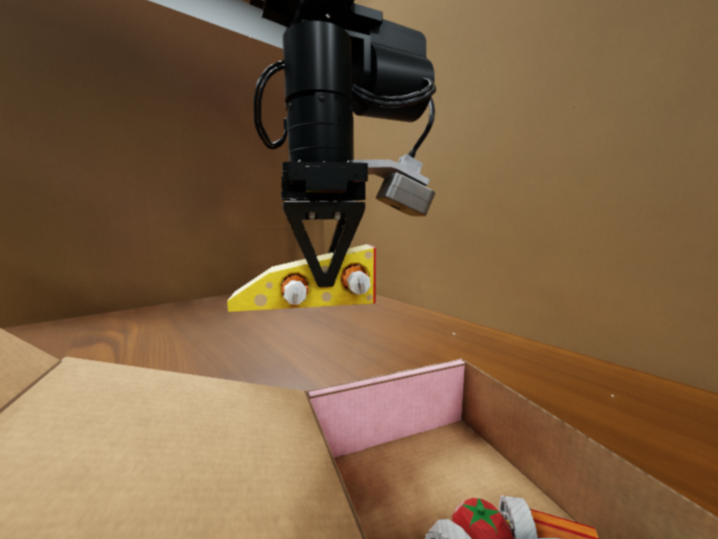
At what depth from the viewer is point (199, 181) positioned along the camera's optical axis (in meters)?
0.77

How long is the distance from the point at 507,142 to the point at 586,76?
0.429 feet

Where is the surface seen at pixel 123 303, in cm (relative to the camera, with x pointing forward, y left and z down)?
(69.7, 56.8, 8.1)

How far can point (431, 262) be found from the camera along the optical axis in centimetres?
70.3

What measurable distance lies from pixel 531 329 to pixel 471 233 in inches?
8.26

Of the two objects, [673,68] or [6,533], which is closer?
[6,533]

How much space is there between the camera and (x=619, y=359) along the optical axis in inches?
18.27

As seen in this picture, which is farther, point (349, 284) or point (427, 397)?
point (427, 397)

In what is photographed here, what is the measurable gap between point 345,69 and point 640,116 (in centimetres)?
43.3

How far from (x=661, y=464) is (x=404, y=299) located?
0.53m

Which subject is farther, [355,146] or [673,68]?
[355,146]

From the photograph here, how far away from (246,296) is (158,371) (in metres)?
0.08

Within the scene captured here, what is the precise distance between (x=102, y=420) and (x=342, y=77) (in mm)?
273

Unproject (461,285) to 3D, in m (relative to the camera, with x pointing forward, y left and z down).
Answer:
(0.650, -0.218, 0.032)

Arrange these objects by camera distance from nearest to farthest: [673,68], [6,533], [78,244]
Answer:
[6,533] < [673,68] < [78,244]

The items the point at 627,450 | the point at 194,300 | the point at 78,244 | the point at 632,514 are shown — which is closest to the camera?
the point at 632,514

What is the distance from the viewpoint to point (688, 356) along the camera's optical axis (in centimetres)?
41.0

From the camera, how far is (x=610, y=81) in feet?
1.42

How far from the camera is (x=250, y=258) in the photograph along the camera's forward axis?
880 millimetres

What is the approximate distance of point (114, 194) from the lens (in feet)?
2.17

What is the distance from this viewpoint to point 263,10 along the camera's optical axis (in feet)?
0.80

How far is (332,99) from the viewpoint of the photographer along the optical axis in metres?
0.23

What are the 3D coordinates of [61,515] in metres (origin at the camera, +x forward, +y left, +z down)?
(0.104, 0.107, 0.088)
